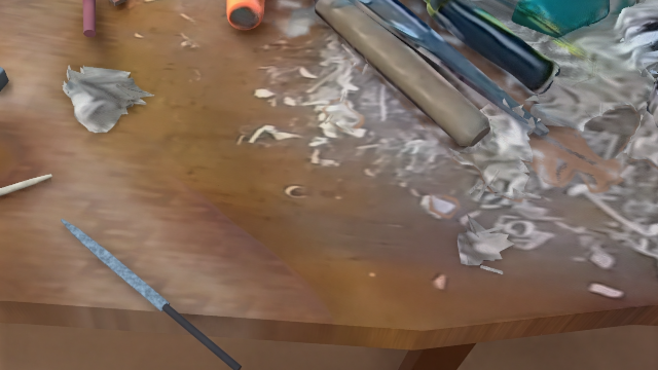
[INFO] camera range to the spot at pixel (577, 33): 546 millimeters
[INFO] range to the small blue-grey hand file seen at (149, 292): 430 millimeters
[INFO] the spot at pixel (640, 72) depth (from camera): 545 millimeters
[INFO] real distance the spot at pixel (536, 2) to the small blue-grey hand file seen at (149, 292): 343 millimeters
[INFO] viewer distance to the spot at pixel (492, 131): 505 millimeters
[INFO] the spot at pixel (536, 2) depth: 557 millimeters
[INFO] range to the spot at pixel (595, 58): 541 millimeters
